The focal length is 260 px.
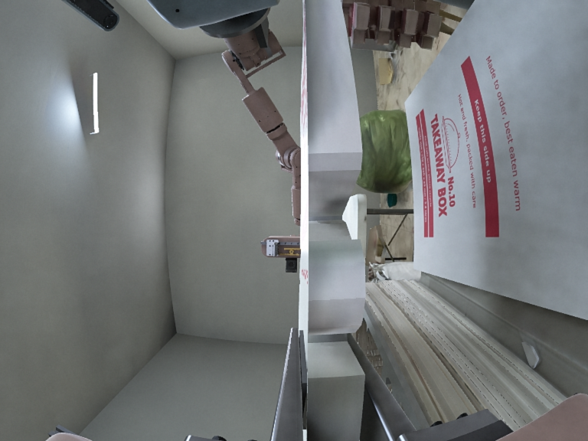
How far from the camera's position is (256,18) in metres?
0.418

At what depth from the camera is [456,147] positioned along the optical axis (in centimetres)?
34.4

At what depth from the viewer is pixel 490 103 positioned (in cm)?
24.4

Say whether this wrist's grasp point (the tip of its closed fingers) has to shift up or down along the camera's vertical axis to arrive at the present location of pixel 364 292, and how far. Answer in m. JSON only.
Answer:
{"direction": "up", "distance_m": 0.048}

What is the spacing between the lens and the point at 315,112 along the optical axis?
0.248ft

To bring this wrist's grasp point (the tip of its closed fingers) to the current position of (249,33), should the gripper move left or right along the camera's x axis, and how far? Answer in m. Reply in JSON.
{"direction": "left", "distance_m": 0.115}

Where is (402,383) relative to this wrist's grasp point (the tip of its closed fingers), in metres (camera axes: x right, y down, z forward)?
(0.091, 0.089, 0.077)

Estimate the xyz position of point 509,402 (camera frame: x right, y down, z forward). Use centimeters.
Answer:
(19.5, 16.4, 13.8)

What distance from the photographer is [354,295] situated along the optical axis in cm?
6.9

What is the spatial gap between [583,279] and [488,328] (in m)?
0.179

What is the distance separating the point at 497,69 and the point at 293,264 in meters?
0.550

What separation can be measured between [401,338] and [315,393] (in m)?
0.293

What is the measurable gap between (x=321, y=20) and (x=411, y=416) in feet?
0.905

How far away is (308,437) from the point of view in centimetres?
5.9

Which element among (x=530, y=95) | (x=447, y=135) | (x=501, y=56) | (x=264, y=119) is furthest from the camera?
(x=264, y=119)

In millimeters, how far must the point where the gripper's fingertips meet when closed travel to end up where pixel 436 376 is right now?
187

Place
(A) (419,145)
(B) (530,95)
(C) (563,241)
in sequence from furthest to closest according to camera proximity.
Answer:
(A) (419,145) → (B) (530,95) → (C) (563,241)

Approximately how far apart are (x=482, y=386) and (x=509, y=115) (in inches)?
11.50

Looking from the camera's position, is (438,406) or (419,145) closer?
(438,406)

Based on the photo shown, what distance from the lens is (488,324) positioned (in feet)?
0.879

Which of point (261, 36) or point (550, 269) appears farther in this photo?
point (261, 36)

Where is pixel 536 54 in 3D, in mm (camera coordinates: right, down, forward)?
(244, -167, 144)

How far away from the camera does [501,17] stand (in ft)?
0.571

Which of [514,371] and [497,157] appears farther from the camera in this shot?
[497,157]

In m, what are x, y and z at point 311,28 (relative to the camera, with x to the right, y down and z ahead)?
(0.007, -0.074, 0.082)

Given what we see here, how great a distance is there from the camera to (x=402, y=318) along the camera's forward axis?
357 millimetres

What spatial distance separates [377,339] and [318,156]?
30.4 cm
